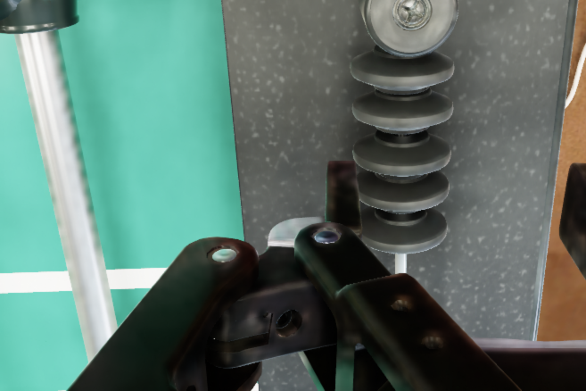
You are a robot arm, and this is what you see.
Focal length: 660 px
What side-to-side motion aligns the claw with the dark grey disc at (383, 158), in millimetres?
17 mm left.
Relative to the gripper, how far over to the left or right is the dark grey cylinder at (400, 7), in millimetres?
13 mm left.
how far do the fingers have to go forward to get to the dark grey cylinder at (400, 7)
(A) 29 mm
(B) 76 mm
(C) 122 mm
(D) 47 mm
A
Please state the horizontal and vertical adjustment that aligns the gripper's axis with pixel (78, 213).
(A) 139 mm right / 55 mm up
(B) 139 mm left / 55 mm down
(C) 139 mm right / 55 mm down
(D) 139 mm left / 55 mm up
B
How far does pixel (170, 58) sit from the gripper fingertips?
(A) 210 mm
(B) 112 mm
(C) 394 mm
A
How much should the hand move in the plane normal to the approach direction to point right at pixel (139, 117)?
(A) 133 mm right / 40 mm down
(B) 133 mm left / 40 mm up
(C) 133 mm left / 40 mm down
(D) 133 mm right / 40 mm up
C
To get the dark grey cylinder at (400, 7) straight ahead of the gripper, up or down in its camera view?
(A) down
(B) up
B
